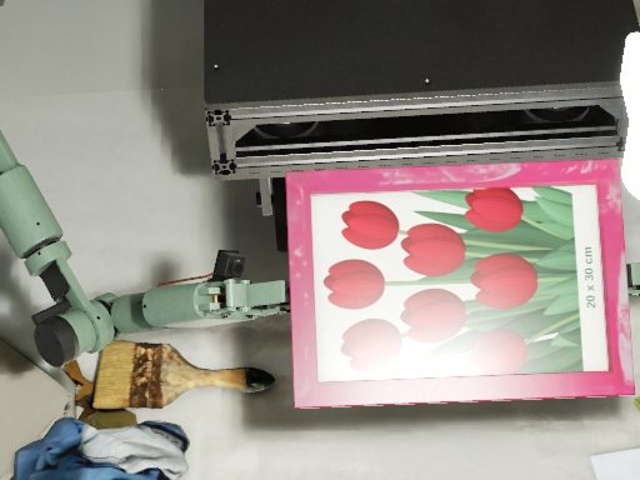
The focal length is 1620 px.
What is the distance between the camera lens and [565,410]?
6.771ft

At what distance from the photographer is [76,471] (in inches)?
77.86

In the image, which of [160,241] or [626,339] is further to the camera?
[160,241]

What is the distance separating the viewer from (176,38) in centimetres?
252.2

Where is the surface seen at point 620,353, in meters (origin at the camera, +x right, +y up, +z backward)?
(0.307, -0.116, -1.656)

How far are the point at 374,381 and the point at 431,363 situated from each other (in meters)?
0.063

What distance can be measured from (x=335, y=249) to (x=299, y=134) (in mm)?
382

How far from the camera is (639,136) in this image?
652mm

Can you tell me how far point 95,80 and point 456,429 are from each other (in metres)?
0.820

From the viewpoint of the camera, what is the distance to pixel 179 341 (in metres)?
2.154

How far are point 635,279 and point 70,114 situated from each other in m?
1.055

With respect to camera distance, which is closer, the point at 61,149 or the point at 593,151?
the point at 593,151

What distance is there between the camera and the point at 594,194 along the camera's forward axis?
1.688 metres

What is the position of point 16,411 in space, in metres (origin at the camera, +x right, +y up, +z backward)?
(-0.389, -0.220, -2.078)

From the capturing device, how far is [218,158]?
1.981 metres

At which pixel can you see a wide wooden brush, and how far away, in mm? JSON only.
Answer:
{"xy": [141, 374], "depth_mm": 2088}

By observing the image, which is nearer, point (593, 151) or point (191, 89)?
point (593, 151)

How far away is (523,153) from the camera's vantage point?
1999 mm
